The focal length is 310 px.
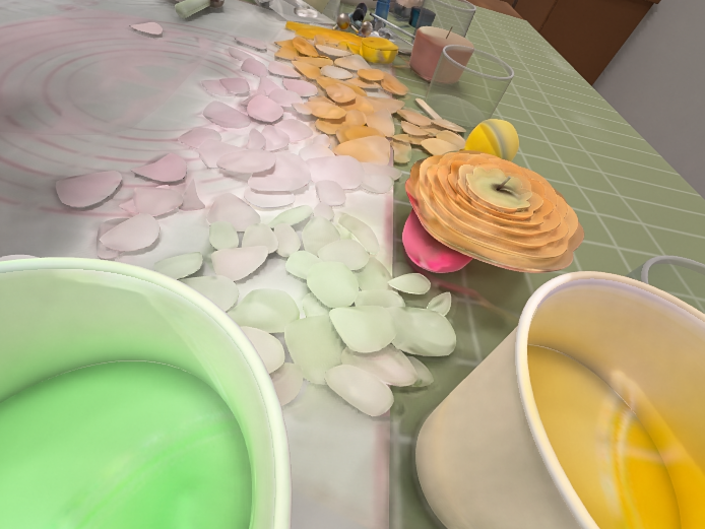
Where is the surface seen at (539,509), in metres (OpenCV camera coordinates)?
(0.037, 0.048, 0.061)

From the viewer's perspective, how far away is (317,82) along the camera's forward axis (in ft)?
1.090

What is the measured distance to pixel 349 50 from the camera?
1.314 feet

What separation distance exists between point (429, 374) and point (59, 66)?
14.12 inches

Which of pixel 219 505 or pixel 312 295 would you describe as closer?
pixel 219 505

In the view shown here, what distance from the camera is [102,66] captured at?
0.266 m

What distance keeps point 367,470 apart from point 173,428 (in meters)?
0.083

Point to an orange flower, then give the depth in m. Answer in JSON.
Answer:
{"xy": [526, 217], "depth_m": 0.161}

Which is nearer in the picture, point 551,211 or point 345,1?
point 551,211

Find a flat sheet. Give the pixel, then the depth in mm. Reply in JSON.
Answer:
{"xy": [73, 84], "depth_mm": 242}

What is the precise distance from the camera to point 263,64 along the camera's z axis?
0.326 m

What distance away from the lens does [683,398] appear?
0.092 metres

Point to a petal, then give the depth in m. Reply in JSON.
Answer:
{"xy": [360, 386], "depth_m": 0.140}

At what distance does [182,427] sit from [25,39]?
382 millimetres

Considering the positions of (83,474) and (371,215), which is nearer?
(83,474)

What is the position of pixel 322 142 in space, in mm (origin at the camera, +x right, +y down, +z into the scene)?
(-24, -99, 259)

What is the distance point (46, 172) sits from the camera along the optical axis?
0.605 feet

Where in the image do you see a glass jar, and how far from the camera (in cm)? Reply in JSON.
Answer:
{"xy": [482, 81], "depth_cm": 30.5}

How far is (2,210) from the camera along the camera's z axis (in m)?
0.163

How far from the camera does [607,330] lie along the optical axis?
0.100m

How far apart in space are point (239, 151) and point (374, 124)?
0.132 meters
